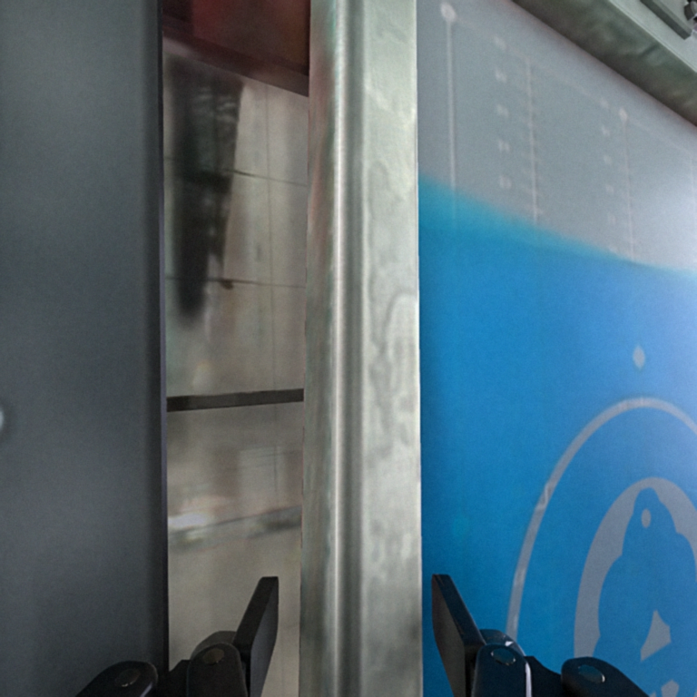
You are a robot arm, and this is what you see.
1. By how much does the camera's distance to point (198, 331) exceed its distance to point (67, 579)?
784mm.
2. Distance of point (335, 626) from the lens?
105mm.
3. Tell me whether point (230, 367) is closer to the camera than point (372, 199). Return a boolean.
False
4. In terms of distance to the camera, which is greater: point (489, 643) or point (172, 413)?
Point (172, 413).
